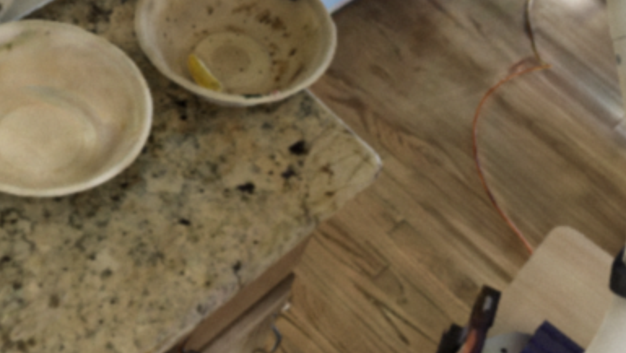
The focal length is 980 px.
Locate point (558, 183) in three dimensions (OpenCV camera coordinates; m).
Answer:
(0.581, 0.015, 2.319)

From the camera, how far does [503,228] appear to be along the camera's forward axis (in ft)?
7.23

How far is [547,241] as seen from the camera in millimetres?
1031

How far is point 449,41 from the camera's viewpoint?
2501 mm

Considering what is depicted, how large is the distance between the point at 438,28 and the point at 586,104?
42.3cm

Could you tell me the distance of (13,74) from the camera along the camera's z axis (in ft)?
3.20

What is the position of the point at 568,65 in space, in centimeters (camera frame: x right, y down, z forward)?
(66.6, -28.8, 255.7)

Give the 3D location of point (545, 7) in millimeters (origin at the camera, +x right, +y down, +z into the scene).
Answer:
(633, -460, 2666)

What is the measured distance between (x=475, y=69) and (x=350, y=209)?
581 millimetres

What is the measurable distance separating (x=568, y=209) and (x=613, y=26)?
1833 millimetres

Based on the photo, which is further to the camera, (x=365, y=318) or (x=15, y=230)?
(x=365, y=318)

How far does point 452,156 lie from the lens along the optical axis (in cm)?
228.6

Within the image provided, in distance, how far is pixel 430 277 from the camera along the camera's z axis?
2081mm

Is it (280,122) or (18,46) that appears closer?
(18,46)

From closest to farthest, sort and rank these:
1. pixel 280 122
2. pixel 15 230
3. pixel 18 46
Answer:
1. pixel 15 230
2. pixel 18 46
3. pixel 280 122

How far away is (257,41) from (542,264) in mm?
387

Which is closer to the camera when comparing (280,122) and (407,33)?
(280,122)

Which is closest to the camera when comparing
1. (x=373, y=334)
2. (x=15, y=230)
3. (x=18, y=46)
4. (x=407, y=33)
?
(x=15, y=230)

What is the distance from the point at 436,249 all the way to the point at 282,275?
103.8 cm

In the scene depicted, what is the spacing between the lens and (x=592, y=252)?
1.04 m

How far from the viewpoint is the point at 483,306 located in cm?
91.3

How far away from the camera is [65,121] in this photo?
3.190 feet

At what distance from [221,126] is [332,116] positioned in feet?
0.41
